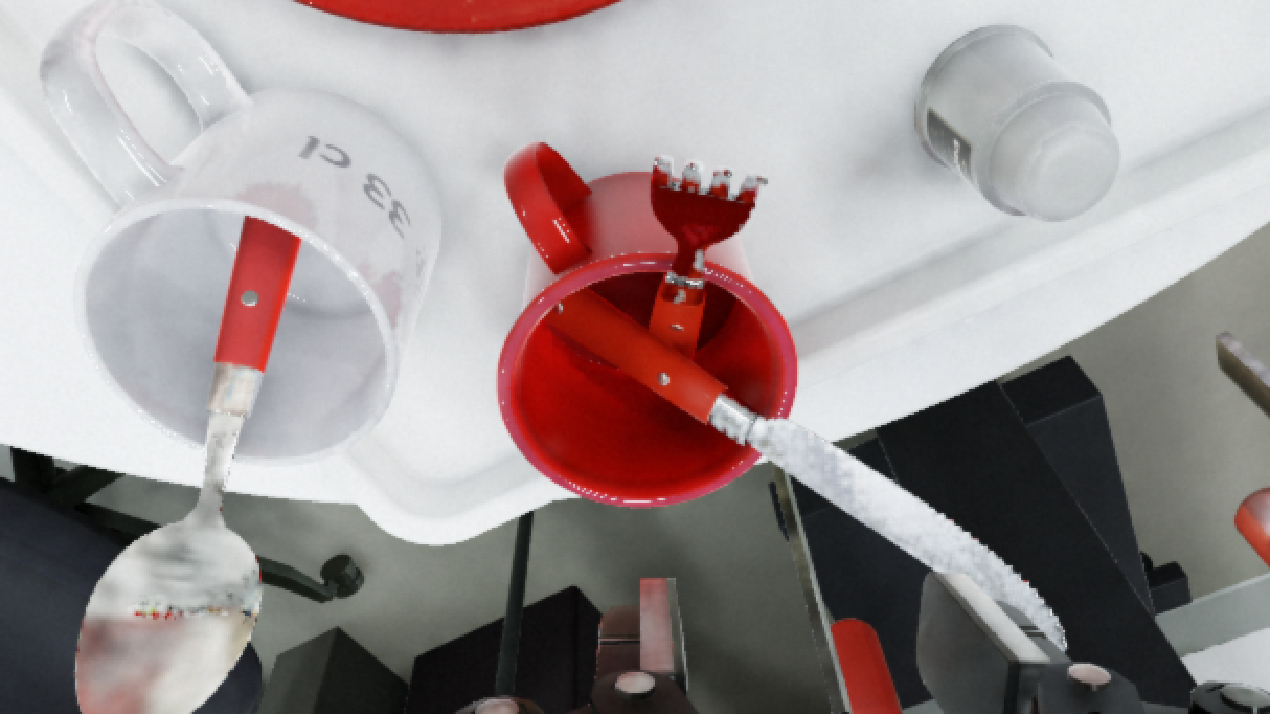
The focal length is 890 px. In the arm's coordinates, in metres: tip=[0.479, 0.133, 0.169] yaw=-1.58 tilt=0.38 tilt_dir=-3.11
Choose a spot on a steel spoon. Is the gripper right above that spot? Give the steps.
Steel spoon: at (183, 633)
Where the gripper would land: (699, 222)
Gap right in the picture ≈ -0.150 m
Gap up in the picture ≈ -0.055 m
Picture right, in the arm's axes = (cos(yaw), sin(yaw)) = (cos(-1.58), sin(-1.58)) = (-0.009, -1.000)
Picture up, in the arm's axes = (-sin(yaw), cos(yaw)) = (1.000, -0.009)
Move = gap right · picture right + gap up · picture up = -0.150 · (-0.009, -1.000) + (-0.055) · (1.000, -0.009) = (-0.054, 0.150) m
Goal = tip + move = (0.479, 0.133) + (-0.054, 0.150) = (0.425, 0.283) m
Distance to move = √((-0.054)² + 0.150²) = 0.159 m
Lined up (within 0.02 m)? 0.159 ≥ 0.02, so no
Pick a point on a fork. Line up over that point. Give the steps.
Fork: at (678, 294)
Where the gripper would land: (699, 222)
Gap right in the picture ≈ -0.013 m
Gap up in the picture ≈ 0.008 m, ignoring height (the point only appears below the landing spot because of the viewpoint)
Picture right, in the arm's axes = (cos(yaw), sin(yaw)) = (cos(-1.58), sin(-1.58)) = (-0.009, -1.000)
Picture up, in the arm's axes = (-sin(yaw), cos(yaw)) = (1.000, -0.009)
Move = gap right · picture right + gap up · picture up = -0.013 · (-0.009, -1.000) + 0.008 · (1.000, -0.009) = (0.008, 0.013) m
Goal = tip + move = (0.479, 0.133) + (0.008, 0.013) = (0.487, 0.146) m
Distance to move = √(0.008² + 0.013²) = 0.015 m
Lined up to begin with (within 0.02 m)? 0.015 < 0.02, so yes
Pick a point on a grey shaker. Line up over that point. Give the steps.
Grey shaker: at (1040, 132)
Where the gripper would land: (699, 222)
Gap right in the picture ≈ 0.085 m
Gap up in the picture ≈ 0.050 m
Picture right, in the arm's axes = (cos(yaw), sin(yaw)) = (cos(-1.58), sin(-1.58)) = (-0.009, -1.000)
Picture up, in the arm's axes = (-sin(yaw), cos(yaw)) = (1.000, -0.009)
Move = gap right · picture right + gap up · picture up = 0.085 · (-0.009, -1.000) + 0.050 · (1.000, -0.009) = (0.049, -0.085) m
Goal = tip + move = (0.479, 0.133) + (0.049, -0.085) = (0.528, 0.048) m
Distance to move = √(0.049² + (-0.085)²) = 0.098 m
Lined up to begin with (within 0.02 m)? 0.098 ≥ 0.02, so no
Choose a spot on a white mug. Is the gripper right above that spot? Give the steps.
White mug: at (273, 174)
Where the gripper would land: (699, 222)
Gap right in the picture ≈ -0.118 m
Gap up in the picture ≈ 0.045 m
Picture right, in the arm's axes = (cos(yaw), sin(yaw)) = (cos(-1.58), sin(-1.58)) = (-0.009, -1.000)
Picture up, in the arm's axes = (-sin(yaw), cos(yaw)) = (1.000, -0.009)
Move = gap right · picture right + gap up · picture up = -0.118 · (-0.009, -1.000) + 0.045 · (1.000, -0.009) = (0.046, 0.118) m
Goal = tip + move = (0.479, 0.133) + (0.046, 0.118) = (0.525, 0.251) m
Distance to move = √(0.046² + 0.118²) = 0.127 m
Lined up (within 0.02 m)? 0.127 ≥ 0.02, so no
